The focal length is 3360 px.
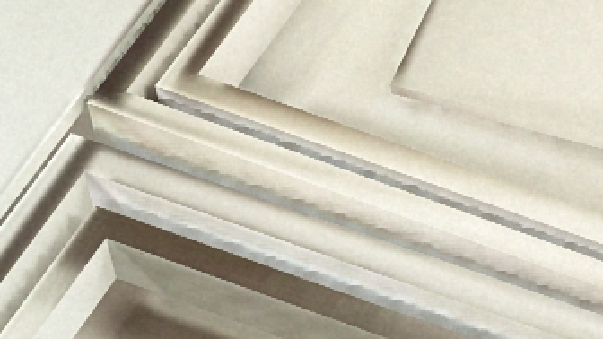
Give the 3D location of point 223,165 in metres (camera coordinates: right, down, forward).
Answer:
(-0.030, -0.001, 1.292)

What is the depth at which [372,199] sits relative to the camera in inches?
49.61

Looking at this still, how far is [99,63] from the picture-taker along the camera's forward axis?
1323mm

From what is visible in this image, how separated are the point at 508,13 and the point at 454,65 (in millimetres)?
34

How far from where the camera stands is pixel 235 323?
1264 mm

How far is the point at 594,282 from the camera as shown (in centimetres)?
122.1

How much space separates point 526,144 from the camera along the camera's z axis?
1.311 m

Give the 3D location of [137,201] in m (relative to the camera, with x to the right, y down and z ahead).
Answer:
(-0.063, 0.012, 1.287)

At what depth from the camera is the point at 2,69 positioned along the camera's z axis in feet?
4.356

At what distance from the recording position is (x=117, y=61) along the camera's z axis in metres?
1.332

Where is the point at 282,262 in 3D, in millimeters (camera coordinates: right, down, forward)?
(-7, 35, 1266)

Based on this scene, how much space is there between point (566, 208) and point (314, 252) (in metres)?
0.094

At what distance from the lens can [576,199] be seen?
50.75 inches

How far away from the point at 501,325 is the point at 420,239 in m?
0.055

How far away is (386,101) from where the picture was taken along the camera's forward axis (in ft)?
4.378
